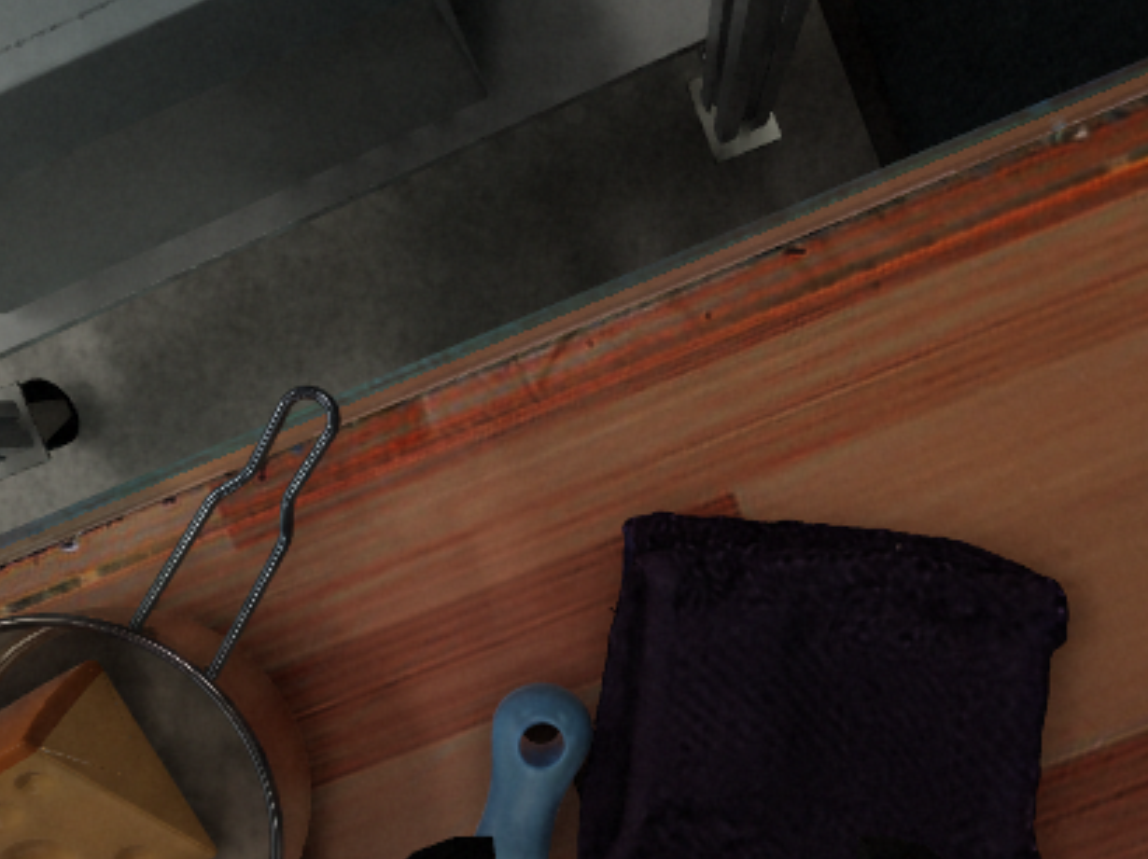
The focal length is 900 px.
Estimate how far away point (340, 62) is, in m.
0.457
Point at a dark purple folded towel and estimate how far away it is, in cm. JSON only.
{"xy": [824, 706], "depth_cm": 20.8}
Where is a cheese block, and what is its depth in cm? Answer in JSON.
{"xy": [51, 832], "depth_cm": 20.3}
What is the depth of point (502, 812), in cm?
20.6
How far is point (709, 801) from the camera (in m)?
0.205
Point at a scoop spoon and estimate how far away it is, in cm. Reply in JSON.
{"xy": [536, 798], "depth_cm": 20.5}
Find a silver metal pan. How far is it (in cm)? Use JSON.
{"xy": [233, 768], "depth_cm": 22.3}
